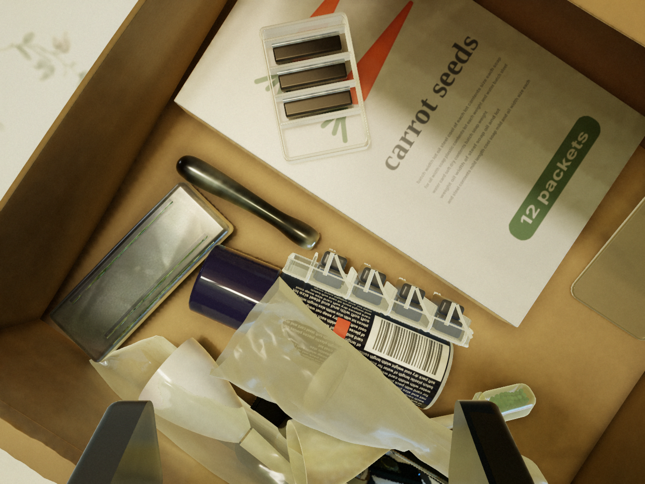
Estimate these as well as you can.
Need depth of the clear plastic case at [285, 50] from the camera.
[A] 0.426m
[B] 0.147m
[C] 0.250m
[C] 0.250m
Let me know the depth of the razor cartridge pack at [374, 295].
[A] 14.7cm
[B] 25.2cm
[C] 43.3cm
[B] 25.2cm
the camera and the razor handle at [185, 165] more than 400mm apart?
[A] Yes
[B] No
[B] No
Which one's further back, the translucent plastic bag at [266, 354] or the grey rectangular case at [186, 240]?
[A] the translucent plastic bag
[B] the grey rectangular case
[B] the grey rectangular case
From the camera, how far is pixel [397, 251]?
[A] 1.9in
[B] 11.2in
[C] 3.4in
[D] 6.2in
[B] 11.2in
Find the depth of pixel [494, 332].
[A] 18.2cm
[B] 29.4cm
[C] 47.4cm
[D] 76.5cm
[B] 29.4cm
